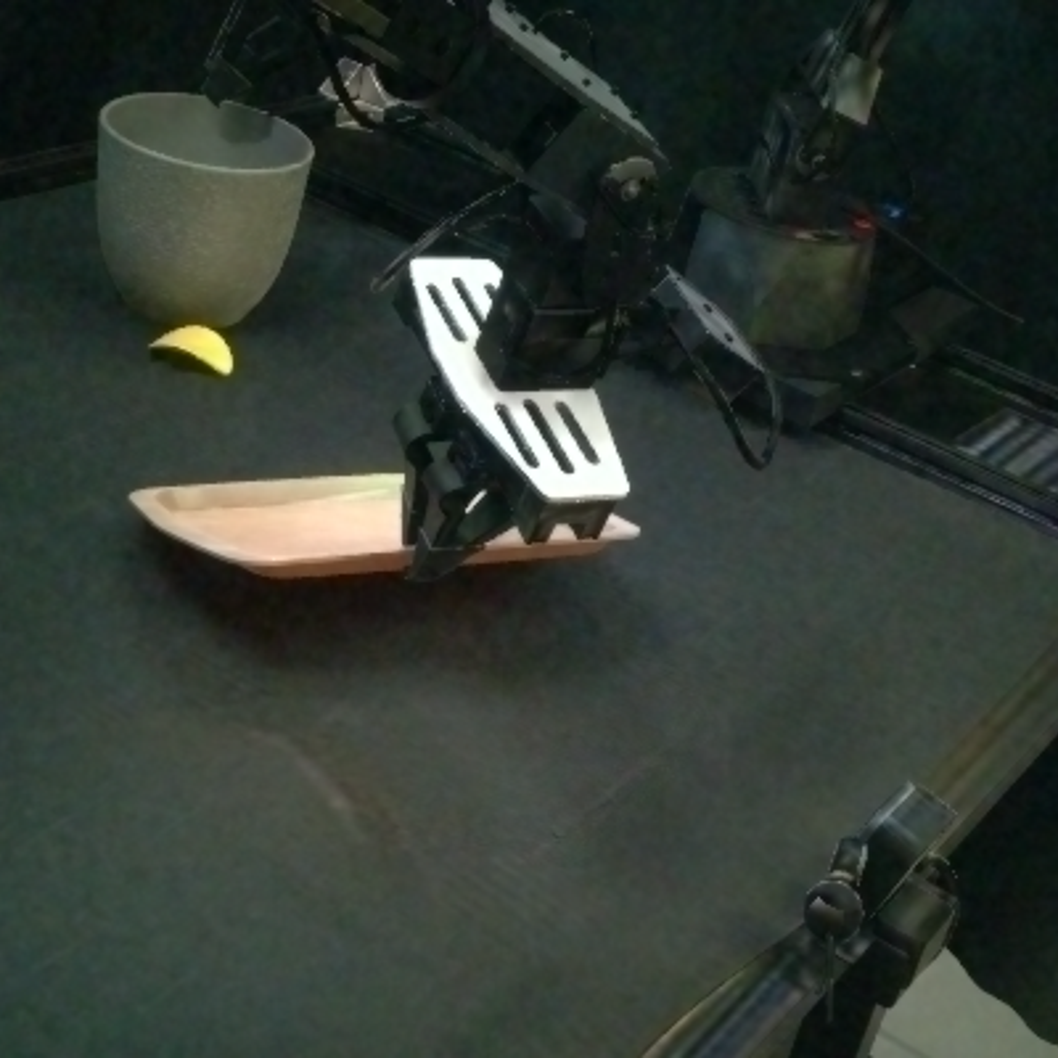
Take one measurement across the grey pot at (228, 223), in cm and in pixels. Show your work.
Physical span ≈ 11.4 cm
Edge pixels: (98, 187), (293, 236)
Span in pixels = √((293 - 98)² + (236 - 187)²) = 201 px
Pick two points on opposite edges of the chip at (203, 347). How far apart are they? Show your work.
Physical span ≈ 4.1 cm
Edge pixels: (166, 334), (232, 357)
Span in pixels = √((232 - 166)² + (357 - 334)²) = 70 px
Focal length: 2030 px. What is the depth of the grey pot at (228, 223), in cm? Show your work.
Depth = focal length · physical span / span in pixels = 2030 · 11.4 / 201 = 115.1 cm
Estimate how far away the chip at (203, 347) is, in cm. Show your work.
Depth = focal length · physical span / span in pixels = 2030 · 4.1 / 70 = 118.9 cm
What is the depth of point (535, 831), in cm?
85.5
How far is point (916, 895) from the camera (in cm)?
86.1
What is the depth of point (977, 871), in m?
1.643
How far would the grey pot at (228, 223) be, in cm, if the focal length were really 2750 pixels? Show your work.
Depth = focal length · physical span / span in pixels = 2750 · 11.4 / 201 = 156.0 cm
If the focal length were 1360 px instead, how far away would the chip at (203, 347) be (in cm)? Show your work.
Depth = focal length · physical span / span in pixels = 1360 · 4.1 / 70 = 79.7 cm
